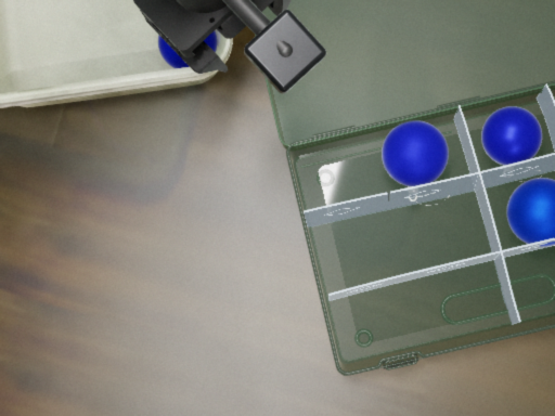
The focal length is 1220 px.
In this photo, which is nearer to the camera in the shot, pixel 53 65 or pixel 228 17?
pixel 228 17

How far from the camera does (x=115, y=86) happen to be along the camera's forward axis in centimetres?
99.2

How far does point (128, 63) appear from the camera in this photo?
1.063 m

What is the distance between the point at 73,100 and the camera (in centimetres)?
104.9

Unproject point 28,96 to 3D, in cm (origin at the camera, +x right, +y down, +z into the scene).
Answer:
(-20.3, -9.1, 99.2)

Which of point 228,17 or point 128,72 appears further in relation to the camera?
point 128,72

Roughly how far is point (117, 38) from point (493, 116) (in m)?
0.333

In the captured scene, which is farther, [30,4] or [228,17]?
[30,4]

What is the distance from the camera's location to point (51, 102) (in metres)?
1.046

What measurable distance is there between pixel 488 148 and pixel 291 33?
0.841 ft

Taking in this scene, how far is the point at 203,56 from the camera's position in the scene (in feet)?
2.898

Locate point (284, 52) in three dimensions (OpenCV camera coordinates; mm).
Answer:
(5, -105, 820)

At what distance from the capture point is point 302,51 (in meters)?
0.822

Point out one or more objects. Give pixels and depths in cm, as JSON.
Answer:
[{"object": "blue ornament ball", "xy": [424, 156], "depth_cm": 98.4}]

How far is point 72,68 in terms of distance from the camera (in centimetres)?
106.5

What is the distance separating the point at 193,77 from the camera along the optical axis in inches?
39.15

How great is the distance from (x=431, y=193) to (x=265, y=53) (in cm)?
24.8

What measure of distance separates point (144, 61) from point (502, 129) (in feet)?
1.032
